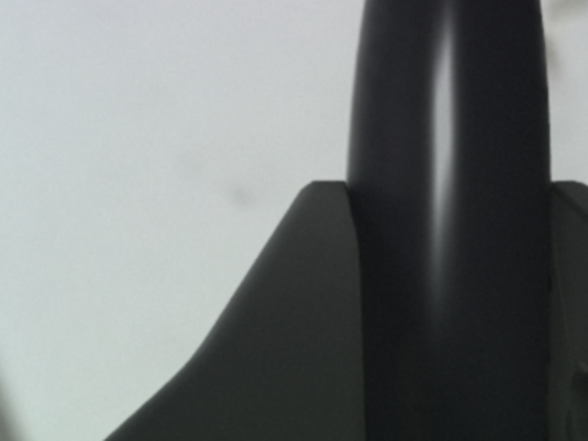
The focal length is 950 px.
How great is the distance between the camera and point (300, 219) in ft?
0.202

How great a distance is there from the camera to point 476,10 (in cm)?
6.6

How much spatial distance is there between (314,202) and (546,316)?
20mm

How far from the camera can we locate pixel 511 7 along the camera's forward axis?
67 mm

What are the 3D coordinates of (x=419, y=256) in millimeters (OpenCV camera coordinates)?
(9, 3, 67)

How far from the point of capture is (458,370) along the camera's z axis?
67 mm

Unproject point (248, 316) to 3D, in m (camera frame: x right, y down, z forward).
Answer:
(-0.002, 0.005, 0.045)

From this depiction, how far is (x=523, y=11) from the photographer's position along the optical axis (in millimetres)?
67

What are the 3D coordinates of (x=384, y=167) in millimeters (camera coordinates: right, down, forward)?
(6, -4, 68)

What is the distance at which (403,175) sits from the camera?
6.7cm

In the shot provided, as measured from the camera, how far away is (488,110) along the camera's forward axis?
66 millimetres

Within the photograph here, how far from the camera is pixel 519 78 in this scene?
0.219 feet

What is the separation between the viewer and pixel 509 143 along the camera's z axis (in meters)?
0.067
